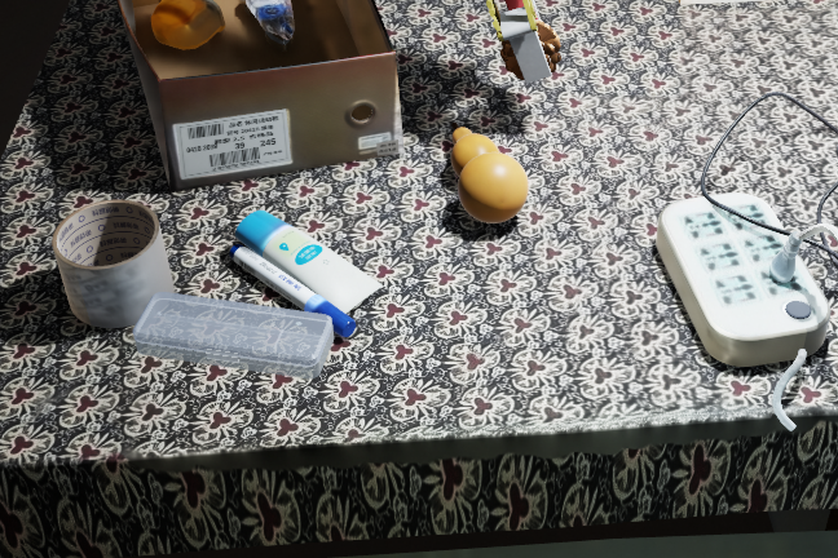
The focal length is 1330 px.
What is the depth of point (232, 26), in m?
1.32
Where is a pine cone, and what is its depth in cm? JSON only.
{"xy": [552, 54], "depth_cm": 113.9}
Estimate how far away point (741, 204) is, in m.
1.07
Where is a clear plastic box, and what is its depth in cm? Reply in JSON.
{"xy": [236, 328], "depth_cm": 97.4}
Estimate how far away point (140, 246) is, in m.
1.05
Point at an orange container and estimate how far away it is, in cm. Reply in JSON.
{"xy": [193, 30], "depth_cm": 126.8}
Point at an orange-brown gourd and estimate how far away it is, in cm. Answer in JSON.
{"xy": [479, 190], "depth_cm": 106.3}
